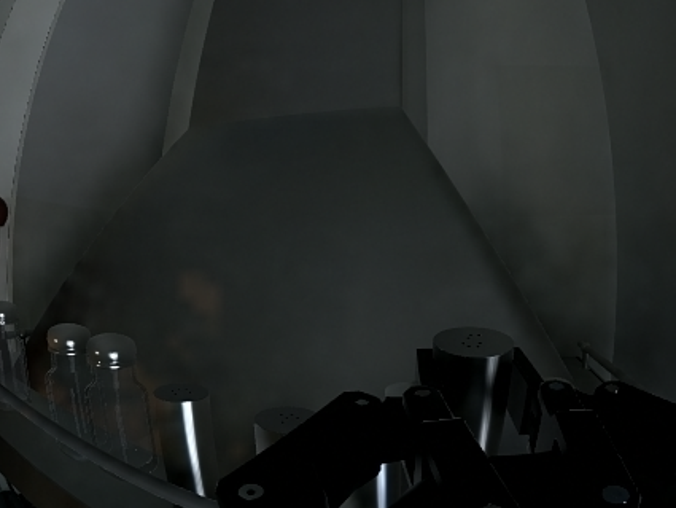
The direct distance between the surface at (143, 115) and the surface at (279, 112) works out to 471 mm.
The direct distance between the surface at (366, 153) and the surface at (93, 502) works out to 348 mm.
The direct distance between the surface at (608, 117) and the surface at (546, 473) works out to 619 mm.
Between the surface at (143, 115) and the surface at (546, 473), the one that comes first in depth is the surface at (546, 473).
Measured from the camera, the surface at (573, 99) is 514 mm away.
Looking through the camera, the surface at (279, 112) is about 409 mm away.
